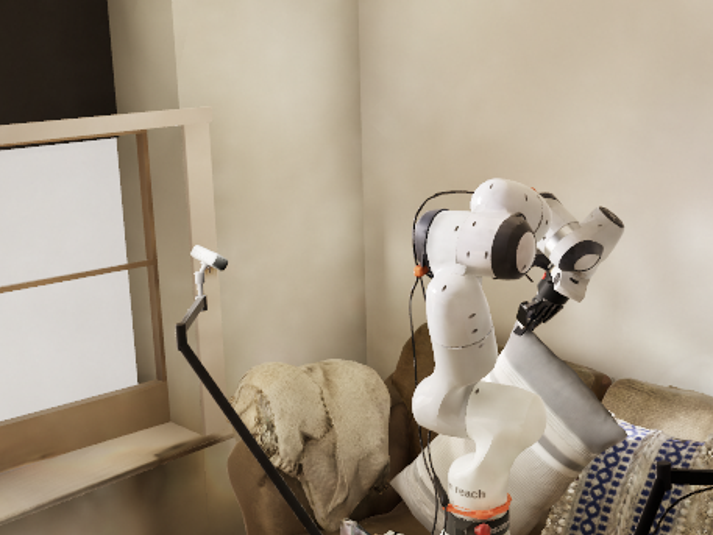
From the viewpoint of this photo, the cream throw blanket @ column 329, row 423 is 2.72 m away.
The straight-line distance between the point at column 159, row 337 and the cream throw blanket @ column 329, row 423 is 0.70 m.
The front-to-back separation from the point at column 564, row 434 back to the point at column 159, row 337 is 1.02 m.
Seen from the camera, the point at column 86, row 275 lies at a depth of 2.89 m.
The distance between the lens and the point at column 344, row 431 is 2.74 m.
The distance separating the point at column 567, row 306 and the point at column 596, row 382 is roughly 0.33 m.
